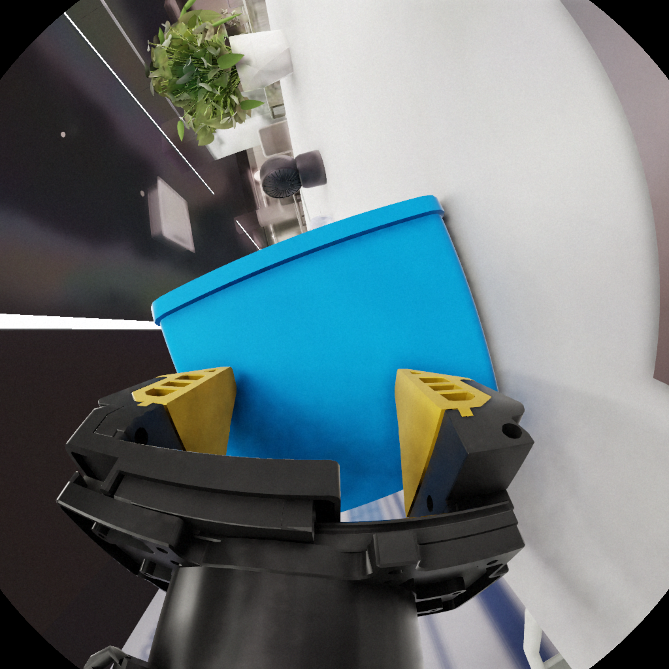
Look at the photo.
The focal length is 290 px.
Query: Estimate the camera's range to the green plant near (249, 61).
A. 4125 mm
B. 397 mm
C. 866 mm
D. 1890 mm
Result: B
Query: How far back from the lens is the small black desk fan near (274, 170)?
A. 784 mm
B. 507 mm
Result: B
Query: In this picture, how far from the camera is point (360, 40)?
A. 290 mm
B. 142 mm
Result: B
